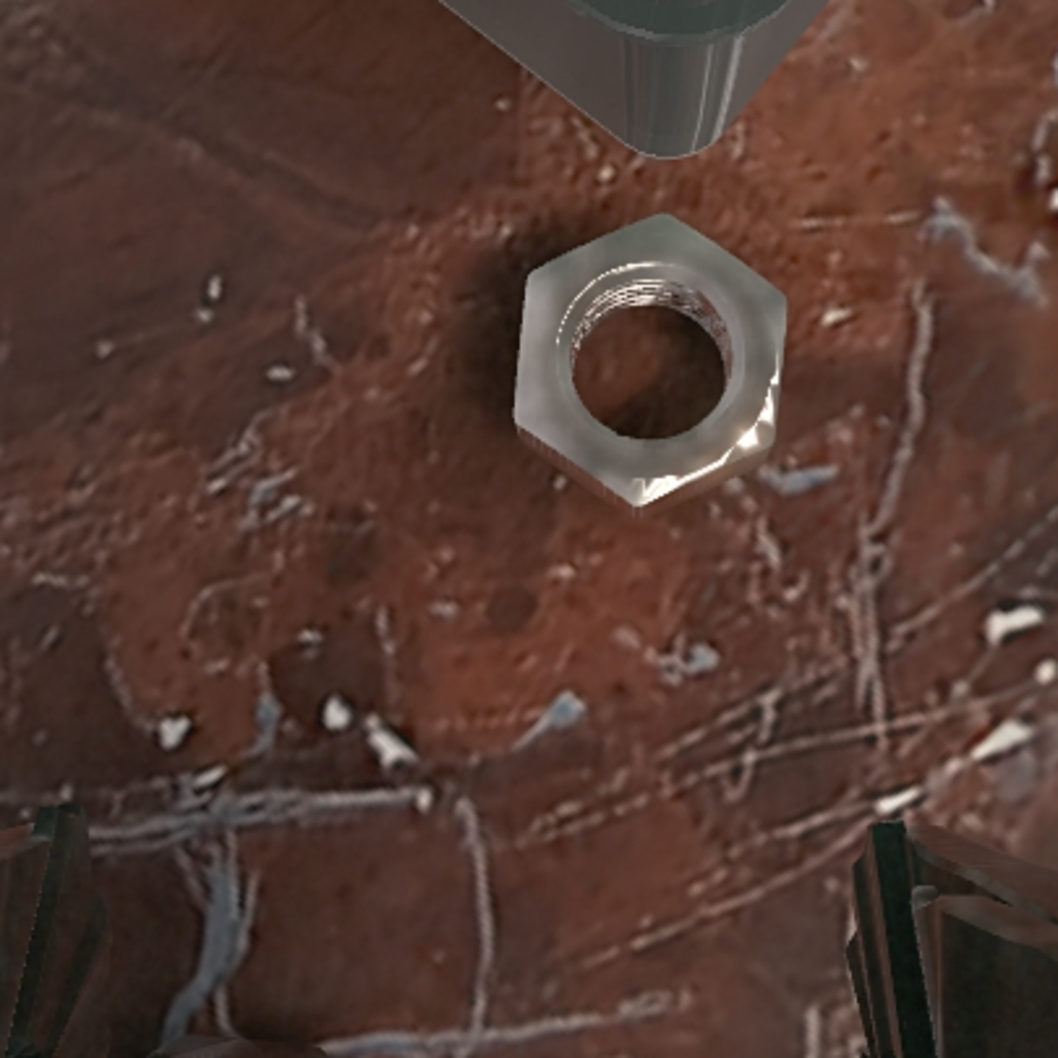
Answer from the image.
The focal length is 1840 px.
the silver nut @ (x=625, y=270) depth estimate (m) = 0.164
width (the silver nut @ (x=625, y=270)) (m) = 0.023
